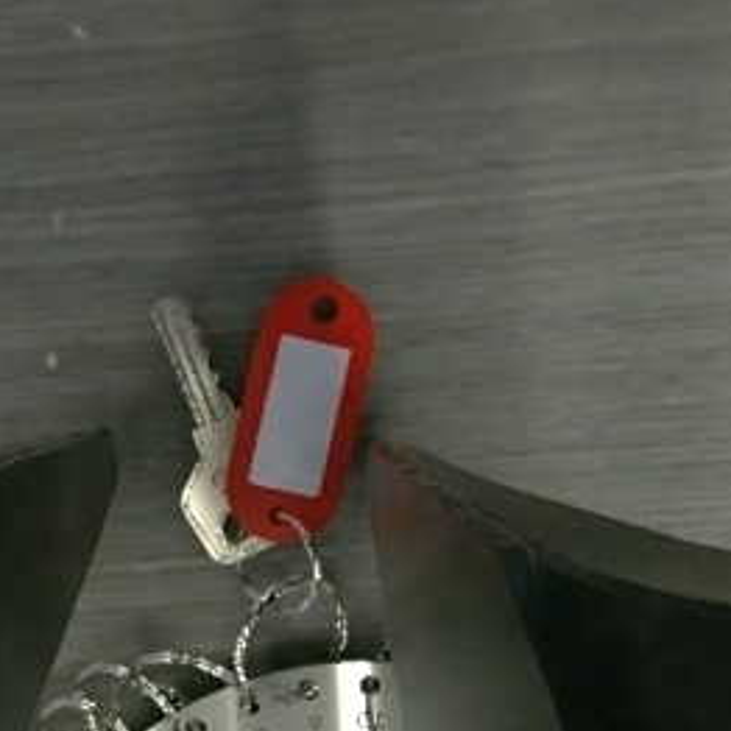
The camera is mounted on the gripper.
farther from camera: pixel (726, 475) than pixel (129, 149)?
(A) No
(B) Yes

(B) Yes

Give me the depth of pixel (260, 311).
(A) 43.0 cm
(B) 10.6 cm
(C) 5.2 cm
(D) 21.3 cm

(B) 10.6 cm

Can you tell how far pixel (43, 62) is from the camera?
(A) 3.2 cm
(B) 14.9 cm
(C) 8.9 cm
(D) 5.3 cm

(C) 8.9 cm

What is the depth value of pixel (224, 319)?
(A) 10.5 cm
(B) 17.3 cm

(A) 10.5 cm

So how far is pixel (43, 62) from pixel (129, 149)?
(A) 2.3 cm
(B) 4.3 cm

(A) 2.3 cm

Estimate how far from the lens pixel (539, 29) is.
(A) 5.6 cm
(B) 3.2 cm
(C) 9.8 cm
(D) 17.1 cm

(C) 9.8 cm

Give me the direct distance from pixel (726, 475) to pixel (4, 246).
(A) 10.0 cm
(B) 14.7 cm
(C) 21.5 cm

(B) 14.7 cm

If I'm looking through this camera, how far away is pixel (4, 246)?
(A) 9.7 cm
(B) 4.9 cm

(A) 9.7 cm

